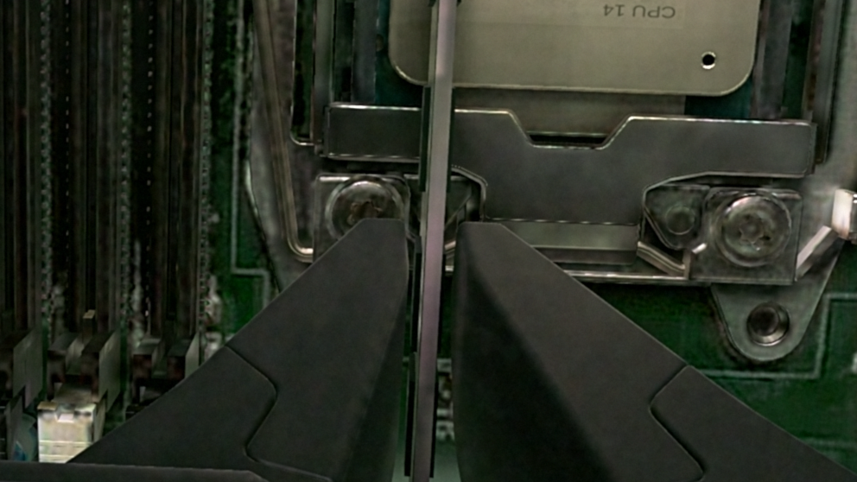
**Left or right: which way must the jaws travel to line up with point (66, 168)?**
Left.

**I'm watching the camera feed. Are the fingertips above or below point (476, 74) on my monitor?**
Below.

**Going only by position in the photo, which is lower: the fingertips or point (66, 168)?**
The fingertips.

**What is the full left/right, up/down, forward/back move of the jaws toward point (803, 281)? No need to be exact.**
5 centimeters to the right; 2 centimeters down; 3 centimeters forward.

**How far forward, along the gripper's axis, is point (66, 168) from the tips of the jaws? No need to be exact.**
3 centimeters.

